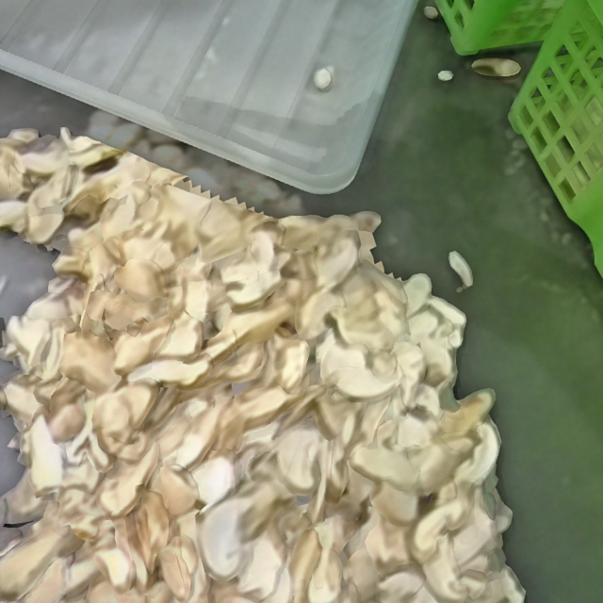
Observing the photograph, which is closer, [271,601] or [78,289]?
[271,601]

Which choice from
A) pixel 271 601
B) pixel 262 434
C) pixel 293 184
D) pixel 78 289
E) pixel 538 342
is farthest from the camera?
pixel 538 342

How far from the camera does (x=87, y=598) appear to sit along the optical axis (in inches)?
9.66

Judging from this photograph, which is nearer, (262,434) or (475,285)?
(262,434)

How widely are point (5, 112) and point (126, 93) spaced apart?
0.196 ft

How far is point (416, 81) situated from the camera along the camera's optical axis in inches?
15.38

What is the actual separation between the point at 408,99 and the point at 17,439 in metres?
0.272

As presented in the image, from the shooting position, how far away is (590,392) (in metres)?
0.333

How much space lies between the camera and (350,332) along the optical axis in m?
0.300

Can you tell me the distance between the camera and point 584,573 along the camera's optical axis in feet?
0.974

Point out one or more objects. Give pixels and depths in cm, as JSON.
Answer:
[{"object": "slice", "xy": [162, 517], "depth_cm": 24.7}, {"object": "green basket", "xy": [568, 193], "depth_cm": 37.1}]

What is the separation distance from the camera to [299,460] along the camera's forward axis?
0.272m

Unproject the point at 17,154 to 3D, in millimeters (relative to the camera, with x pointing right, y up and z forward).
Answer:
(-132, 69, 310)

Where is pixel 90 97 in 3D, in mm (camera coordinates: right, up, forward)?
(-98, 95, 308)

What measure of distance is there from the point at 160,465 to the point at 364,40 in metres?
0.268

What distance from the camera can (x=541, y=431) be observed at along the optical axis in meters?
0.320

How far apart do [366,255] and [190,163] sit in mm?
101

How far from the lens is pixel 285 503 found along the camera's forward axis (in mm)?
265
